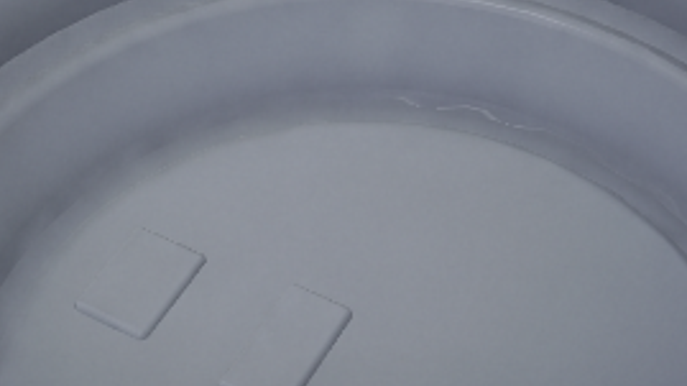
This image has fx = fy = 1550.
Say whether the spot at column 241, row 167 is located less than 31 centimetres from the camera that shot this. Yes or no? Yes.
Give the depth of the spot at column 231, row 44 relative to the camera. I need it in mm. 136 millimetres, roughly.
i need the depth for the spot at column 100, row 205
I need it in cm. That's 13.2 centimetres.
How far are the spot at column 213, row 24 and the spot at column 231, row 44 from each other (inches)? It's about 0.1 inches.
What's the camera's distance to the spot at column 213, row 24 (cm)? Its depth is about 13.4 centimetres.
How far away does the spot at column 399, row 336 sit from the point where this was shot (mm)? Maybe 123 millimetres.
